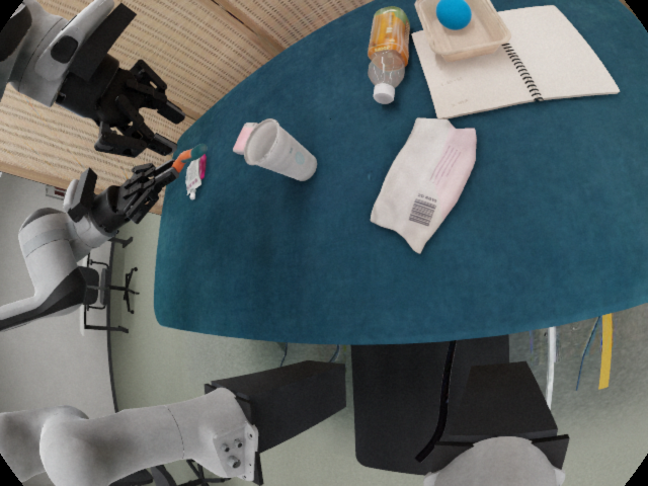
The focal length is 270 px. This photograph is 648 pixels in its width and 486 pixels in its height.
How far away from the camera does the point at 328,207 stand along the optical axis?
405mm

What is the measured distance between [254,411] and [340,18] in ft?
2.909

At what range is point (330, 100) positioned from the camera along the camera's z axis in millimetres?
447

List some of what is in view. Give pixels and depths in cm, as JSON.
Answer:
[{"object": "white spiral notebook", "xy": [533, 58], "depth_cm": 23.2}, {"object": "blue ball", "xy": [451, 13], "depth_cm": 27.0}, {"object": "clear bottle", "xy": [394, 30], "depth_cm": 32.1}]

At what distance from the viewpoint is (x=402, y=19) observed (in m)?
0.326

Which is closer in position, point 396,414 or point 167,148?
point 167,148

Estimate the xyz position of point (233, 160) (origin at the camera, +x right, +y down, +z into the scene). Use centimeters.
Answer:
(-21.9, -19.9, 59.7)

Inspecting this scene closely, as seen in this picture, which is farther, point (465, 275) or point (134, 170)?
point (134, 170)

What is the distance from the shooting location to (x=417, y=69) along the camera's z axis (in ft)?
1.154

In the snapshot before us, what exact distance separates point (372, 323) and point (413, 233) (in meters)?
0.127

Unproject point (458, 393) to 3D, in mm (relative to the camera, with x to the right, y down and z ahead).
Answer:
(430, 482, 684)

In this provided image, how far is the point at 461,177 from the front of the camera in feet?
0.933

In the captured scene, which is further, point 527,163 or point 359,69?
point 359,69

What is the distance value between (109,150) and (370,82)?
408 mm

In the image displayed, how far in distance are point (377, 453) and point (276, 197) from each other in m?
0.973

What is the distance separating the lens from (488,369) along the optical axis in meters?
0.473

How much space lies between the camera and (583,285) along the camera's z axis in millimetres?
188

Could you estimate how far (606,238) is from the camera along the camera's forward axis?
17.5 cm
